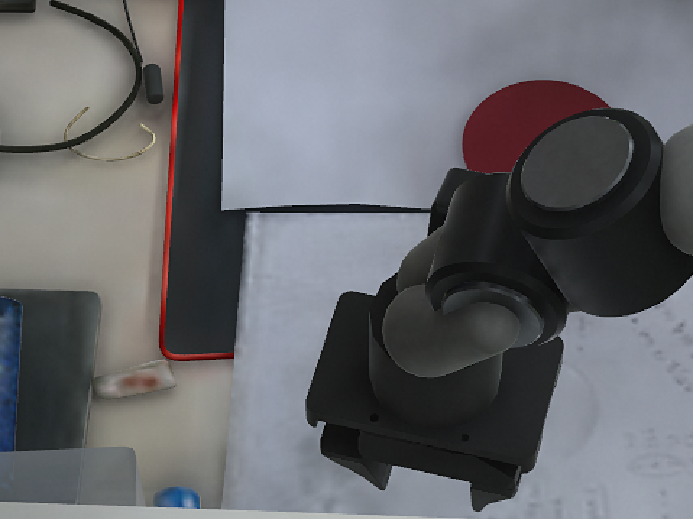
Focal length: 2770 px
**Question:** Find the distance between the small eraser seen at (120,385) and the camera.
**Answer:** 1.40 meters

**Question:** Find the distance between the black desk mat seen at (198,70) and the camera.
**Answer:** 1.52 meters

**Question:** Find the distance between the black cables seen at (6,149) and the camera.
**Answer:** 1.48 meters

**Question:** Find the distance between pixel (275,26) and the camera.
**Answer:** 1.53 meters

